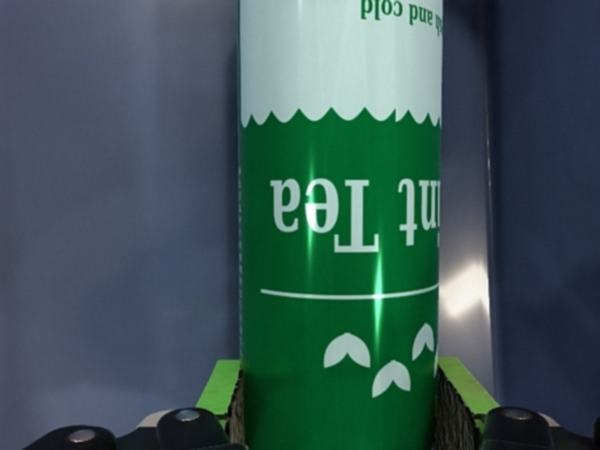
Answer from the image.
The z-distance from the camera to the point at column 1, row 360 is 17 cm.
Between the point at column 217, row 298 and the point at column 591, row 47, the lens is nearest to the point at column 591, row 47.
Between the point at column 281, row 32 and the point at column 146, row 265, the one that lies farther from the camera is the point at column 146, row 265.
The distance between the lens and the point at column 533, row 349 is 18 cm.
